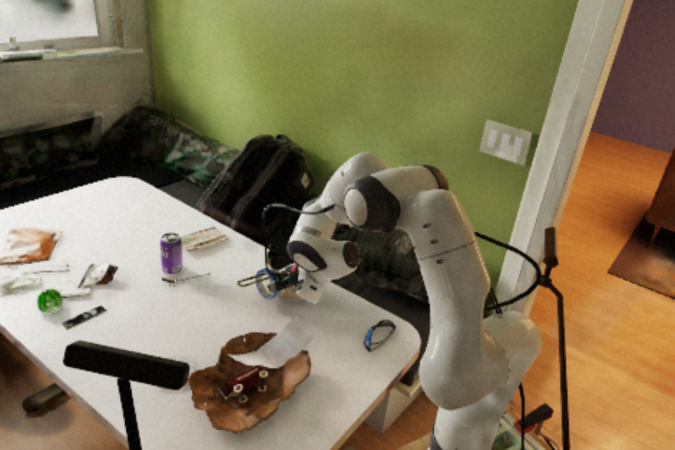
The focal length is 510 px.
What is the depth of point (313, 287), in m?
1.332
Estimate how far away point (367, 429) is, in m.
2.061
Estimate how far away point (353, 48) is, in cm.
207.1
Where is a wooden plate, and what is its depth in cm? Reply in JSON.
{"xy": [228, 413], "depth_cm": 114.9}
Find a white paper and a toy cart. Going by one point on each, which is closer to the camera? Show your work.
White paper: at (294, 330), depth ≈ 133.7 cm
Toy cart: at (242, 383), depth ≈ 120.4 cm
Compare the depths: 120.4 < 133.7
Answer: toy cart
